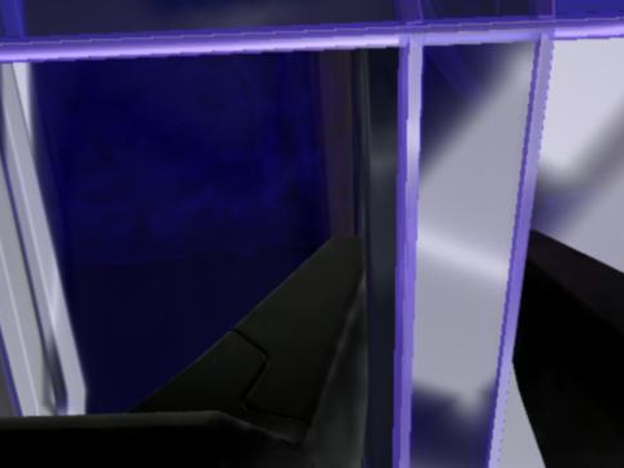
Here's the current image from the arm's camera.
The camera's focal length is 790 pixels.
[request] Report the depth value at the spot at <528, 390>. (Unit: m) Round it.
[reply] 0.09 meters
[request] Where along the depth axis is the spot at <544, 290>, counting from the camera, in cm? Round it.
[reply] 9 centimeters
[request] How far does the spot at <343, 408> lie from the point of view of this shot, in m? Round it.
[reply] 0.08 meters
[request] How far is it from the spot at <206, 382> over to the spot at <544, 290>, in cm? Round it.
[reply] 4 centimeters
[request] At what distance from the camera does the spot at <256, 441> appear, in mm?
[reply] 42 millimeters
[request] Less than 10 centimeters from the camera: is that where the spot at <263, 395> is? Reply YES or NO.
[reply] YES
